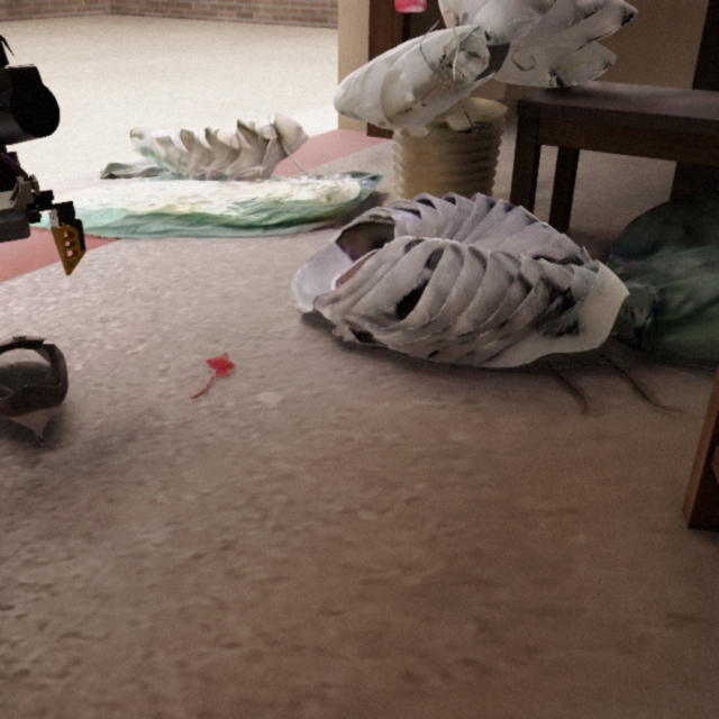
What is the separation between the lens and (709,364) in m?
1.067

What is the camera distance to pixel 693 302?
111.5 centimetres

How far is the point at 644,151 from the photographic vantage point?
4.094 feet

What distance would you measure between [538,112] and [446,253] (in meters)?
0.398

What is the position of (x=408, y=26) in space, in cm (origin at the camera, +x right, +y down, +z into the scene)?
(14.5, -98.7, 232.4)

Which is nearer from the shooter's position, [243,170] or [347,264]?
[347,264]

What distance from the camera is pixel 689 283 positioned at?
45.77 inches

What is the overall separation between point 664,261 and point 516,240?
0.282 meters

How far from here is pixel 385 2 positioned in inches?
90.26

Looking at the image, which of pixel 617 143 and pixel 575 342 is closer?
pixel 575 342

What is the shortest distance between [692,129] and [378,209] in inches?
19.46

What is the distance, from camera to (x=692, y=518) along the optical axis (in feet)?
2.572

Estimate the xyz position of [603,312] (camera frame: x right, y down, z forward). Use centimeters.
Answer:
(32.9, -6.3, 105.6)

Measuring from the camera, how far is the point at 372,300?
1074 mm

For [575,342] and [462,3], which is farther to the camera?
[462,3]

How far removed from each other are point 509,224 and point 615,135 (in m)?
0.249

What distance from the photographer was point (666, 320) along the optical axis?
110.0 centimetres
